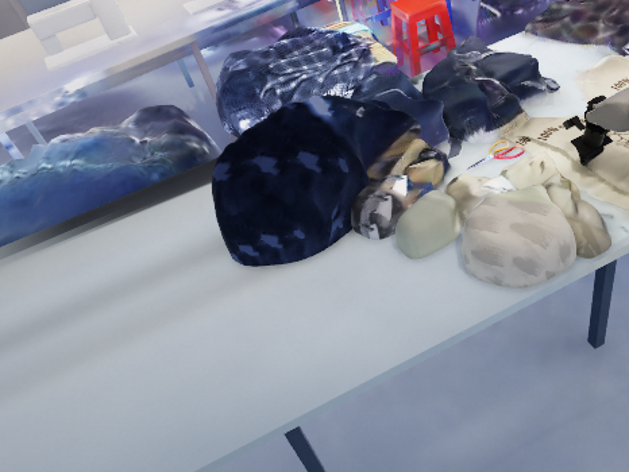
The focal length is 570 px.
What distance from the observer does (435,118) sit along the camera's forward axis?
1916 mm

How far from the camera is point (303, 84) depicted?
2.98 metres

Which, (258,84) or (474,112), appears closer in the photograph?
(474,112)

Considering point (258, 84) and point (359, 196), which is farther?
point (258, 84)

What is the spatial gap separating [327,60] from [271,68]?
0.949 feet

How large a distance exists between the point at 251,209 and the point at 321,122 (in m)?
0.37

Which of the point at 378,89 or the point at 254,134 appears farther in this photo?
the point at 378,89

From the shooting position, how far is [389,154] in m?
1.83

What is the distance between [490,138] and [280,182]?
0.76 meters

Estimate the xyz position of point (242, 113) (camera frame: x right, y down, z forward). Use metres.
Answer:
(-0.360, -0.625, 3.011)

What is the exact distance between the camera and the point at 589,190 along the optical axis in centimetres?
161.8

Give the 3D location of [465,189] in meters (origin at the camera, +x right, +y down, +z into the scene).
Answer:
(0.442, -0.138, 1.646)

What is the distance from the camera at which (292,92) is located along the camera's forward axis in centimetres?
298.3

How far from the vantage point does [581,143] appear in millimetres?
1583

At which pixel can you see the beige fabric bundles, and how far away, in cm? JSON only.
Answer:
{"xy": [567, 194], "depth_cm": 147.0}

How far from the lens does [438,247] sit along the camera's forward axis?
5.288ft

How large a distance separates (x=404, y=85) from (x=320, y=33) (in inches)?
52.26

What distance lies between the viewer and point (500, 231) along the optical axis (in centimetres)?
143.1
